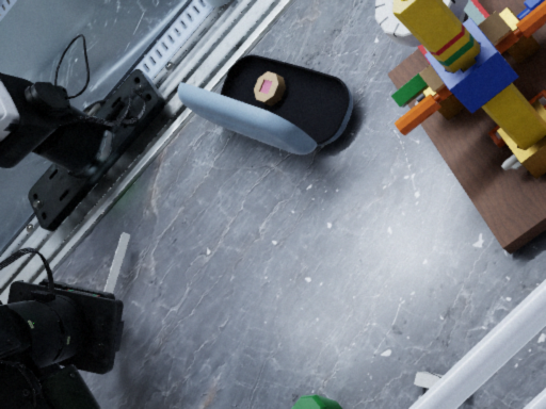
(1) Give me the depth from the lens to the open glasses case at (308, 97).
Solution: I'd say 804 mm.
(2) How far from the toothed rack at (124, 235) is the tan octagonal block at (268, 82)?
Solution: It's about 216 mm.
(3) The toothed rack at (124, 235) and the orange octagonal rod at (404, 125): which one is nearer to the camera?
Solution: It looks like the orange octagonal rod is nearer.
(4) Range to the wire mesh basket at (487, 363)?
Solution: It's roughly 171 mm from the lens.
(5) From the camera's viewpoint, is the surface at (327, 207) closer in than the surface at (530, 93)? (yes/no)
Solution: no
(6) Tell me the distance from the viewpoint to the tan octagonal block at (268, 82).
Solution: 830 mm or so.
